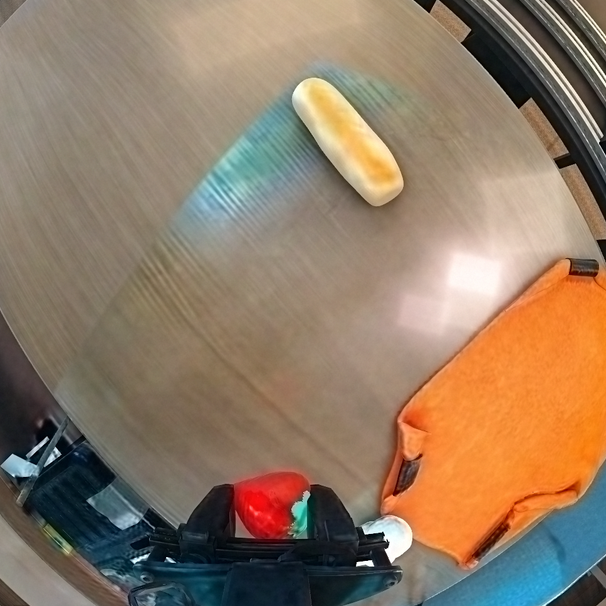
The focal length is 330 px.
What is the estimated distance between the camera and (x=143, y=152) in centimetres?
19.6

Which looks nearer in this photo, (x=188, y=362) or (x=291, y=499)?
(x=291, y=499)

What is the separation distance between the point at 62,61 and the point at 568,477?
63.6 cm

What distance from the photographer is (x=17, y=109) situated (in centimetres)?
18.3

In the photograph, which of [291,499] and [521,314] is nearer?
[291,499]

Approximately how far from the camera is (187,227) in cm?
20.4

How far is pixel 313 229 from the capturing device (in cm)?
20.6

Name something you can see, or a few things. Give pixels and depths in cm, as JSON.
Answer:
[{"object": "orange cloth", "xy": [501, 464], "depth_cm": 23.1}, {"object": "bread", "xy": [378, 177], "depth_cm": 17.5}]

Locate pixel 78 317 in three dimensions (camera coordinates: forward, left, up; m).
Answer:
(0.210, 0.168, -0.015)

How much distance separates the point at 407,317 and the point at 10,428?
419 millimetres

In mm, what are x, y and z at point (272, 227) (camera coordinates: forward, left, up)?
(205, 19, 48)

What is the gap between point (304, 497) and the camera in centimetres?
14.1

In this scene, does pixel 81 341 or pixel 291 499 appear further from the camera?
pixel 81 341

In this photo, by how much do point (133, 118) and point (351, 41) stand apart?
172mm

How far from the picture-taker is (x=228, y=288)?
0.688 feet

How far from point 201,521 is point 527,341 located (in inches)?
9.64

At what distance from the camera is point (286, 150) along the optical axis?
0.652ft

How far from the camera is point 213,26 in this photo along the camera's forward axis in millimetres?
183
